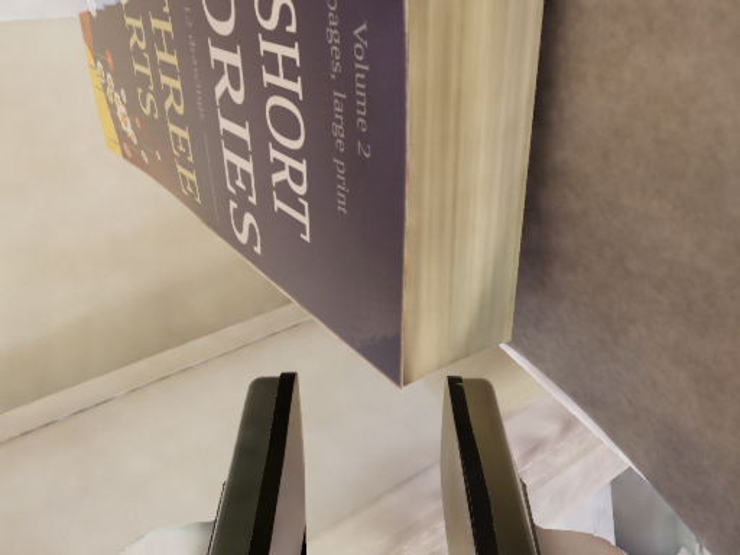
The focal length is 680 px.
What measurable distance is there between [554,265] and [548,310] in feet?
0.045

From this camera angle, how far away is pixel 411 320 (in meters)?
0.119

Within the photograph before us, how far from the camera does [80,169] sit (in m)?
0.523

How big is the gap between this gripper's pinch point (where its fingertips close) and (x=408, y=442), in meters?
0.239

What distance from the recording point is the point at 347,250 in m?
0.128

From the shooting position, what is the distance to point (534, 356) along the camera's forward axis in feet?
0.533

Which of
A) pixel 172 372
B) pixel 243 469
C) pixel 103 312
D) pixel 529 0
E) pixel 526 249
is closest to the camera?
pixel 243 469

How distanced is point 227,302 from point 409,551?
1.244ft

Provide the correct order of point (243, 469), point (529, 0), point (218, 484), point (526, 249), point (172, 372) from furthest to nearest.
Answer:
point (172, 372) > point (218, 484) > point (526, 249) > point (529, 0) > point (243, 469)

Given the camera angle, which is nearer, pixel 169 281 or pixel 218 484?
pixel 218 484

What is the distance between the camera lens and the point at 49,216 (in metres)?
0.516

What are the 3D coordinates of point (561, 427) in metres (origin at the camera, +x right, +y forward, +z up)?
(0.091, 0.323, -0.071)

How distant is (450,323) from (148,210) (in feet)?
1.577

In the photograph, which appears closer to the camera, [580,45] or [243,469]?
[243,469]

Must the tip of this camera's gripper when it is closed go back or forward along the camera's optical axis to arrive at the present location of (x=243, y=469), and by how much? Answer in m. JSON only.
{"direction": "back", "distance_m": 0.023}

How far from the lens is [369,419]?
368 mm

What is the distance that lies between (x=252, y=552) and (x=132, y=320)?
528 millimetres

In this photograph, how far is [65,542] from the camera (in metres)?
0.309

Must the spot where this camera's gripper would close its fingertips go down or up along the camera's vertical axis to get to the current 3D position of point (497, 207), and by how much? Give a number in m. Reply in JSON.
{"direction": "up", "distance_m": 0.036}

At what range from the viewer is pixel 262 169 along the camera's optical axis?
0.490 feet

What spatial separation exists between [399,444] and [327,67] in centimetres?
25.4

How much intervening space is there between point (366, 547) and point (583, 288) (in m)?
0.171

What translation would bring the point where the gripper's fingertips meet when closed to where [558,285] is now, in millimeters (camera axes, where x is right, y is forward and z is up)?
(39, 33, 21)

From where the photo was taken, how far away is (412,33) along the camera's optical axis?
3.80 inches

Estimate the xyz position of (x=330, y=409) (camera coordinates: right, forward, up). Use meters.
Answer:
(-0.023, 0.388, -0.076)

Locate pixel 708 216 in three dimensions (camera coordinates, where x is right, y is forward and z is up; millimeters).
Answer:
(51, 103, 9)

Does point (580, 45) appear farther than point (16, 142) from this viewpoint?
No
